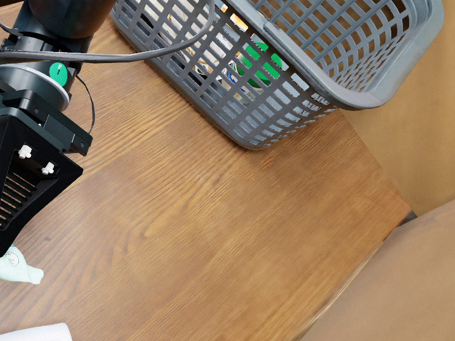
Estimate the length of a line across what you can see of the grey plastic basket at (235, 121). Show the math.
Physical size ≈ 36.4 cm
Edges: (161, 74), (408, 74)
Apparent size = 408 − 161 = 247 px
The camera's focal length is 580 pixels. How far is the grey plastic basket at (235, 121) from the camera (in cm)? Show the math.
Depth = focal length × physical size / apparent size = 580 × 36.4 / 247 = 85.5 cm
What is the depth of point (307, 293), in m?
0.911
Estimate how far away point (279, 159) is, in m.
0.985
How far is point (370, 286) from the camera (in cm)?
85.7
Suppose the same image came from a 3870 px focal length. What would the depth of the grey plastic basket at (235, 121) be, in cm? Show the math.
Depth = focal length × physical size / apparent size = 3870 × 36.4 / 247 = 570.3 cm
